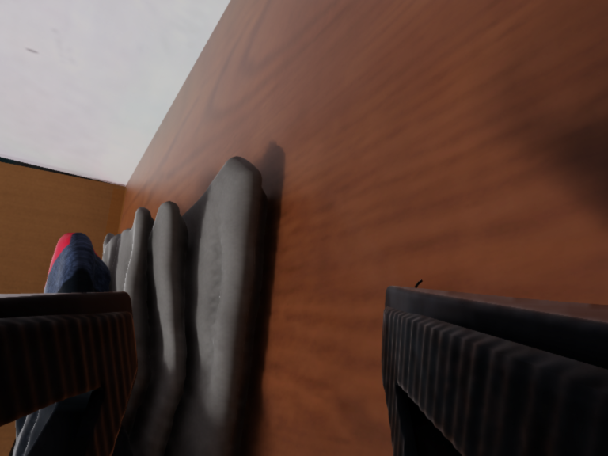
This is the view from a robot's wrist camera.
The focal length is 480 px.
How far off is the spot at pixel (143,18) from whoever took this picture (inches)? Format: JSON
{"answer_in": 19.2}
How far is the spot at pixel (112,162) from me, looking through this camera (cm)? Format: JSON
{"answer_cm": 83.3}
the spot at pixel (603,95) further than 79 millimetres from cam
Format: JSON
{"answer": true}
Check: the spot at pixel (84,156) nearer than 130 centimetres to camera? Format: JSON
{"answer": true}
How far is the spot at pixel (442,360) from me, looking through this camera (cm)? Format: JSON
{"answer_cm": 4.1}
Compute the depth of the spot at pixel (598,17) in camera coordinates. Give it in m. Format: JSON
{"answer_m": 0.116}
